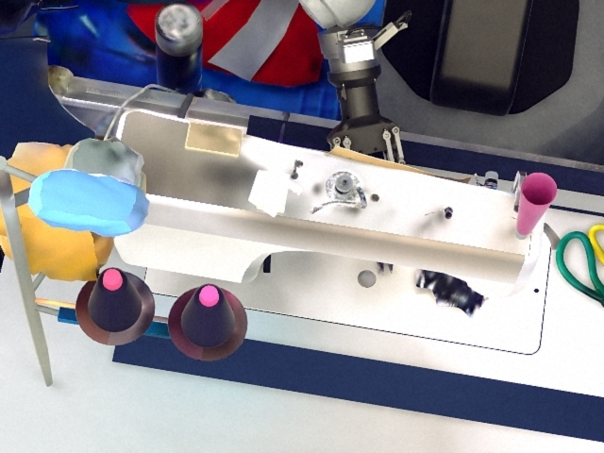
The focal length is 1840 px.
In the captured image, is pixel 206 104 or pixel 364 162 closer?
pixel 364 162

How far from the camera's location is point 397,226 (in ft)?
7.066

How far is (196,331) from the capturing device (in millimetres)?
1959

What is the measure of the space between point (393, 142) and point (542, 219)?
0.269m

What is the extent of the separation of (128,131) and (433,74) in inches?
33.74

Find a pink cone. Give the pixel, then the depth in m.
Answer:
(530, 195), 2.080 m

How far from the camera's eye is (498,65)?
9.412ft

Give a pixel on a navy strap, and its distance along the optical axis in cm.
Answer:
(271, 363), 230.9 cm

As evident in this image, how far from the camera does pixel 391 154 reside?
2.350m

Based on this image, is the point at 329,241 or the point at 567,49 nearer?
the point at 329,241

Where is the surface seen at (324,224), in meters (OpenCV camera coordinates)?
(0.026, -0.003, 2.149)

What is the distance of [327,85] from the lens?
2715 mm

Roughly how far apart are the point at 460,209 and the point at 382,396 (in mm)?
281

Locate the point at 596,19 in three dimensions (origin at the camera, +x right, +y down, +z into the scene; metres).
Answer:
(0.482, -0.339, 3.012)

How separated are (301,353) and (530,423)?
11.78 inches

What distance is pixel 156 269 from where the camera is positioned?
7.716 ft

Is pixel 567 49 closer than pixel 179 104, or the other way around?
pixel 179 104

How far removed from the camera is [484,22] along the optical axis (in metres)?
2.854

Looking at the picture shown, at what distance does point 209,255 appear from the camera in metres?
2.281
